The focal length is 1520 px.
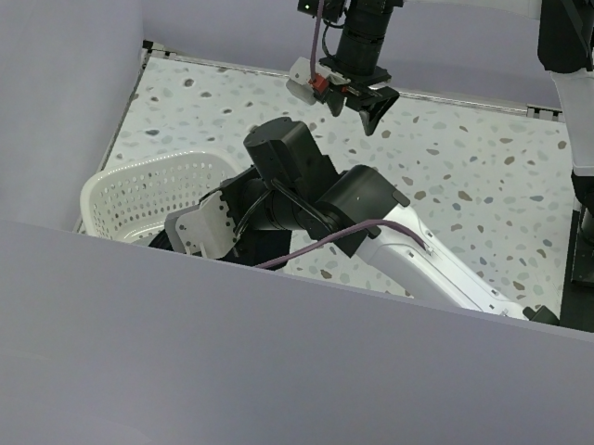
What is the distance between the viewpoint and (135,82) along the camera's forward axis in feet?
8.043

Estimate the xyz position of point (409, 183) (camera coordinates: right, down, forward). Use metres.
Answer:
(0.171, -0.060, 2.294)

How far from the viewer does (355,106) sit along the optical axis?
6.580 feet

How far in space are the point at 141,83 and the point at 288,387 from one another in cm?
141.4

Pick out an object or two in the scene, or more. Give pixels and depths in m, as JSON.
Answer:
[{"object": "white plastic laundry basket", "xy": [149, 164], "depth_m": 2.173}]

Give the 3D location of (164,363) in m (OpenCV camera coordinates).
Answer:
(-0.095, 0.102, 1.093)

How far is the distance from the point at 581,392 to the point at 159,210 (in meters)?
1.291

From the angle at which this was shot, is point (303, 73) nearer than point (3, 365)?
No

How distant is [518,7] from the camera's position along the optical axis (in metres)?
1.905

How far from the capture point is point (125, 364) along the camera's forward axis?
1.106 m

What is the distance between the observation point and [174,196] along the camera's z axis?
226.9 centimetres

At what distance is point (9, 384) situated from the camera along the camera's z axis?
1161 mm

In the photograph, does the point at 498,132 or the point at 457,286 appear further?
the point at 498,132

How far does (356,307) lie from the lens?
99.0 centimetres

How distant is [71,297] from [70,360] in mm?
76

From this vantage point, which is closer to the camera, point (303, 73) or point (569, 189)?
point (303, 73)

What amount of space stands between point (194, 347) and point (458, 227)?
1211 mm

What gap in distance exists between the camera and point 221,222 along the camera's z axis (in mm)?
1652
